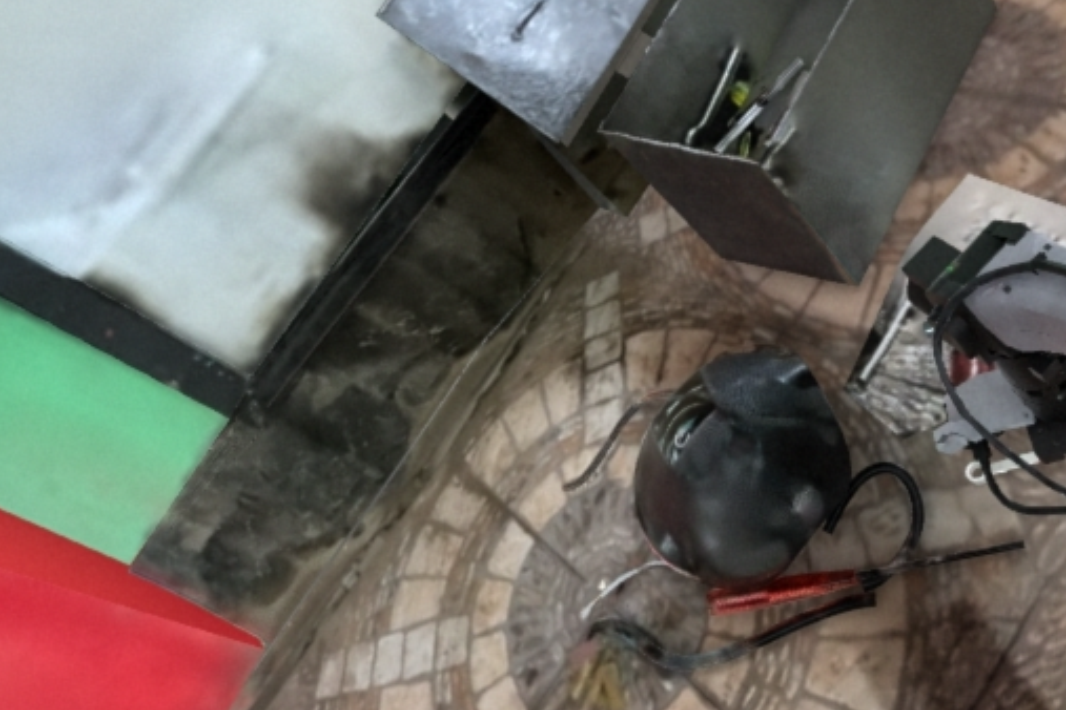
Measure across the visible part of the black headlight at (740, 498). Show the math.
Actual span ≈ 25.9 cm
Opposite edges: (716, 355), (756, 586)
Apparent span = sqrt((756 - 716)^2 + (586 - 355)^2) = 234 px
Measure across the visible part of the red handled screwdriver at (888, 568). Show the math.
Actual span ≈ 30.8 cm
Opposite edges: (706, 606), (1023, 540)
Apparent span = sqrt((1023 - 706)^2 + (606 - 540)^2) = 324 px
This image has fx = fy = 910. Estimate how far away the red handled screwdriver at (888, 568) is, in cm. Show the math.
Distance from the camera = focal length * actual span / apparent span = 910 * 30.8 / 324 = 86.5 cm
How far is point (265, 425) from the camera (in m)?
1.153
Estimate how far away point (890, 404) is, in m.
0.945
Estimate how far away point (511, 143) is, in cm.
124.8
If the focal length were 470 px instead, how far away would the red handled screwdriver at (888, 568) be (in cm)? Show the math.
Distance from the camera = focal length * actual span / apparent span = 470 * 30.8 / 324 = 44.7 cm
